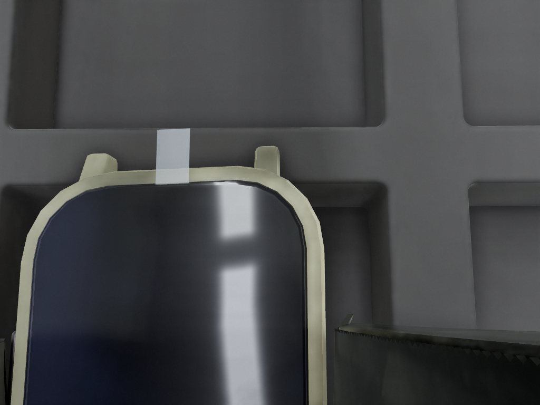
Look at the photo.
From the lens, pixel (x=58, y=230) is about 8.3 cm away.
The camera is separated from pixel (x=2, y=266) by 10.0 cm.
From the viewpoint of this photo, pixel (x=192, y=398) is 8.0 cm away.
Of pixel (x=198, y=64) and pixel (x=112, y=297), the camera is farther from pixel (x=198, y=64).
